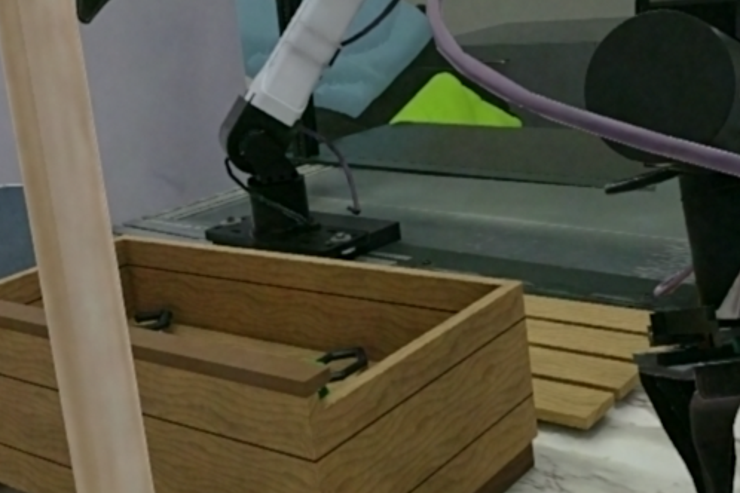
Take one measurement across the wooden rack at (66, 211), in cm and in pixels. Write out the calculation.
Actual span ≈ 2.3 cm
Opposite edges: (13, 124), (91, 111)
Span in the image = √((91 − 13)² + (124 − 111)²) = 79 px
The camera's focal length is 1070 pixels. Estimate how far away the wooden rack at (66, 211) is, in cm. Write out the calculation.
Depth = focal length × actual span ÷ span in the image = 1070 × 2.3 ÷ 79 = 31.2 cm
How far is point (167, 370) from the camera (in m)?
0.529
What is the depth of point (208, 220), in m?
1.360
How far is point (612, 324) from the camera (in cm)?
80.1
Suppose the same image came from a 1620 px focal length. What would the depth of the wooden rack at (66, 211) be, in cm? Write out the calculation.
Depth = focal length × actual span ÷ span in the image = 1620 × 2.3 ÷ 79 = 47.2 cm
